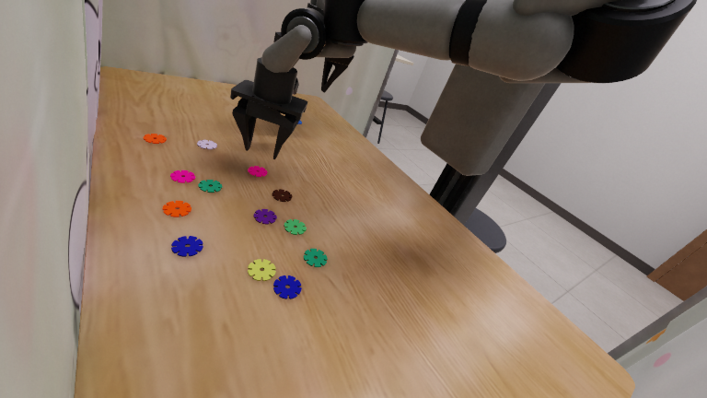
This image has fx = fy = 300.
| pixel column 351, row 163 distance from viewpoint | 67.3 centimeters |
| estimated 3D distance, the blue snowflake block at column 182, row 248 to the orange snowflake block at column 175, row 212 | 6.6 centimeters |
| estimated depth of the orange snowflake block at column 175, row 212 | 38.5 centimeters |
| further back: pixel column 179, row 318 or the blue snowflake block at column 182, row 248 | the blue snowflake block at column 182, row 248 |
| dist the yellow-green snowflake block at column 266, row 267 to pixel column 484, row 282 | 34.4 centimeters |
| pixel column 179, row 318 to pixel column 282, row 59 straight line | 32.2 centimeters |
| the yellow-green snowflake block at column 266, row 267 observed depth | 36.0 centimeters |
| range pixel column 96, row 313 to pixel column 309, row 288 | 20.1 centimeters |
